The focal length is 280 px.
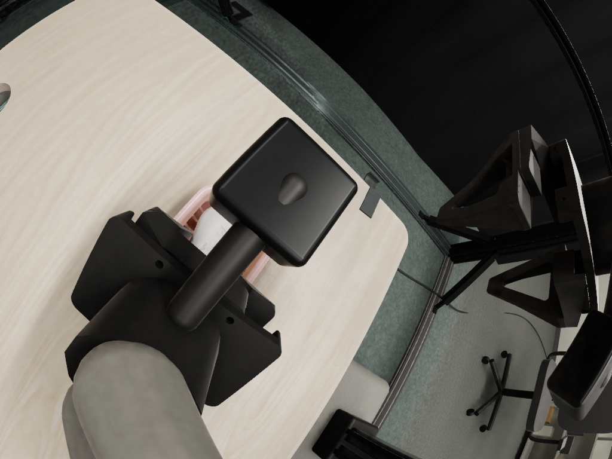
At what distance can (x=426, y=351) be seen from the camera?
120.7 centimetres

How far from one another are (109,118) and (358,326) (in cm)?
35.2

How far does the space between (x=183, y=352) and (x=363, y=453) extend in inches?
27.37

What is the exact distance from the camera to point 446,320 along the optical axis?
1.319 meters

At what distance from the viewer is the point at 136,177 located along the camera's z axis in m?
0.221

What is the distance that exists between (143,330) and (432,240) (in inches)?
58.18

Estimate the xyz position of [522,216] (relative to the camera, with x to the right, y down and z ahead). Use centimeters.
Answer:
(10.2, -0.6, 10.4)

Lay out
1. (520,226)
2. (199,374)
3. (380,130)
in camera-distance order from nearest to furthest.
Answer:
(199,374) < (520,226) < (380,130)

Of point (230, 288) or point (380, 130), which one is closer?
point (230, 288)

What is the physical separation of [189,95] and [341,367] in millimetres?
344

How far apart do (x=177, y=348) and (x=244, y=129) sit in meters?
0.252

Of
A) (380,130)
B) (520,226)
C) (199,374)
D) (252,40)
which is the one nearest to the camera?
(199,374)

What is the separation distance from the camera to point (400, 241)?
362mm

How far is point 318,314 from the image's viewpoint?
283 millimetres

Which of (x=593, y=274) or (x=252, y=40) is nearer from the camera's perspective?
(x=593, y=274)

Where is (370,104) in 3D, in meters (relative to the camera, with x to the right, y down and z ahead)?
(0.346, -0.668, 1.354)

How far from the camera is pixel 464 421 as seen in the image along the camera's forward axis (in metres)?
1.300

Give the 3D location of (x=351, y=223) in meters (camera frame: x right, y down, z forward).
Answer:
(0.054, -0.007, 0.327)

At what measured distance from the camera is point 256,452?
0.711 ft

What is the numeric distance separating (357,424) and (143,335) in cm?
78.0

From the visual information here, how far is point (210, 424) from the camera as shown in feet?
0.674

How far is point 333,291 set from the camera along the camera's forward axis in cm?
29.7

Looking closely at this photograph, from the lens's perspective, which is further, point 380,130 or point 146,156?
point 380,130
